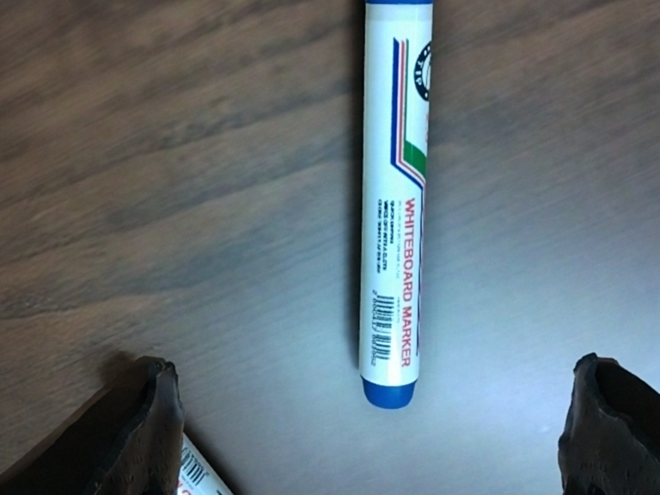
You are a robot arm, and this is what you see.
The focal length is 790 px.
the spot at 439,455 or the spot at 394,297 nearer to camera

spot at 394,297

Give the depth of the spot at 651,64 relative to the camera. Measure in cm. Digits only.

18.9

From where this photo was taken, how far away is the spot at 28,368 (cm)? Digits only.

22.3

